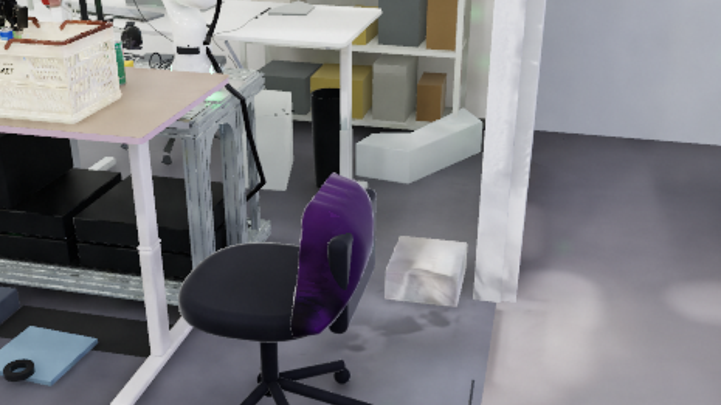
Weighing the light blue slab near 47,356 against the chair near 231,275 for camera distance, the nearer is the chair.
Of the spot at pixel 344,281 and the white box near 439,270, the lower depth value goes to the spot at pixel 344,281.
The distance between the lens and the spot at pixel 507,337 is 2.76m.
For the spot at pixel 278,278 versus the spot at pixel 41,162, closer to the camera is the spot at pixel 278,278.
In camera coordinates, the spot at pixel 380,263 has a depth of 3.25m.
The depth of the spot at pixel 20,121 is 2.09m.
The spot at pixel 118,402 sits 2.39m from the camera.
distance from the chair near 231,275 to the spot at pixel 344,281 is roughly 0.41m
